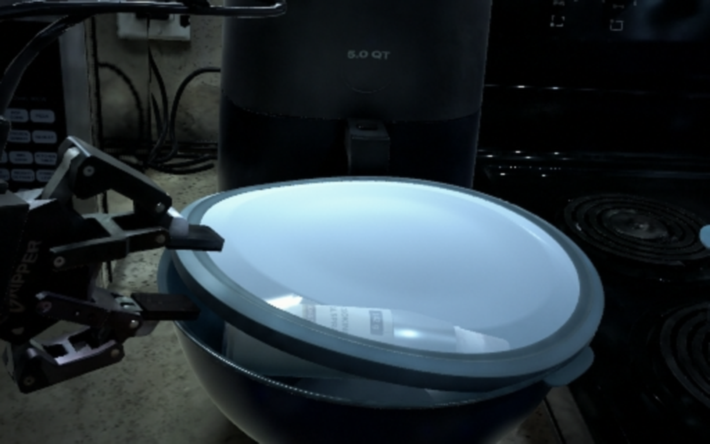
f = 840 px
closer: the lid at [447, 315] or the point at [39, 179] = lid at [447, 315]
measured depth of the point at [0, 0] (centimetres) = 60
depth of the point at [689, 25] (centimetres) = 91
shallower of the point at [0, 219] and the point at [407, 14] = point at [0, 219]
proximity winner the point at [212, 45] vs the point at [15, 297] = point at [15, 297]
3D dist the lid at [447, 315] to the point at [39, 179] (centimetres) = 35
